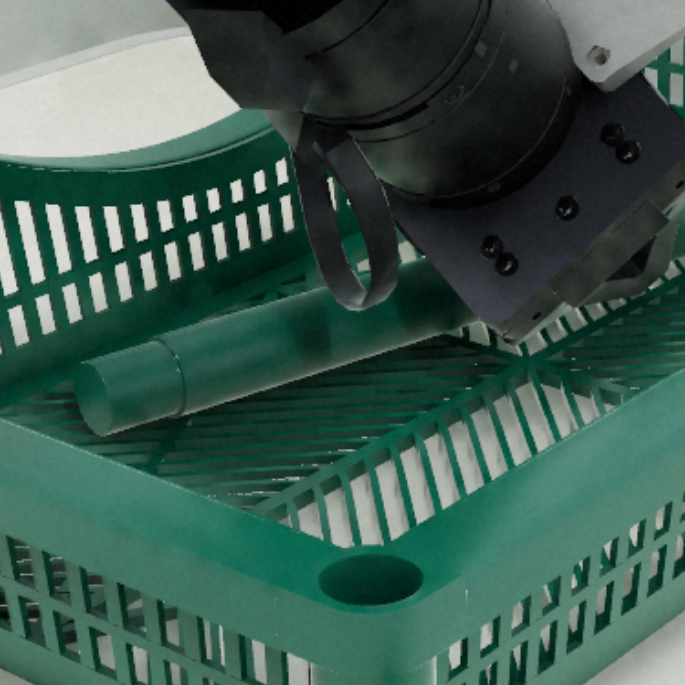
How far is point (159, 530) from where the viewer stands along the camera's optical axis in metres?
0.38

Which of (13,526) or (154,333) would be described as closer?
(13,526)

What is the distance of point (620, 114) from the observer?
52.4cm

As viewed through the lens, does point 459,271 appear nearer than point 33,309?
Yes

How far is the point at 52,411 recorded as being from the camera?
1.848 feet

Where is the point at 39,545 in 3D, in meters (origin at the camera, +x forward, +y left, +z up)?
(0.395, 0.053, -0.036)

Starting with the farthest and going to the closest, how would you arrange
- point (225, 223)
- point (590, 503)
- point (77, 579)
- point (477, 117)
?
1. point (225, 223)
2. point (477, 117)
3. point (77, 579)
4. point (590, 503)

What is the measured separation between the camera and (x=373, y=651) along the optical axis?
0.35 meters

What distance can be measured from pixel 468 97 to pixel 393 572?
155mm

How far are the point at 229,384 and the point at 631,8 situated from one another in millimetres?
131

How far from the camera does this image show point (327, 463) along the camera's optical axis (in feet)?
1.76

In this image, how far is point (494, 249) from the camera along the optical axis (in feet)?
1.73

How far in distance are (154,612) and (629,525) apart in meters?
0.09

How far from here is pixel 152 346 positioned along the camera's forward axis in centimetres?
54.5

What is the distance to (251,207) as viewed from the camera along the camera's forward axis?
637 mm

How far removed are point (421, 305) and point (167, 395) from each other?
0.250 feet

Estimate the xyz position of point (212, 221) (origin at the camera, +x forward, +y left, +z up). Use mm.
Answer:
(626, 36, 33)
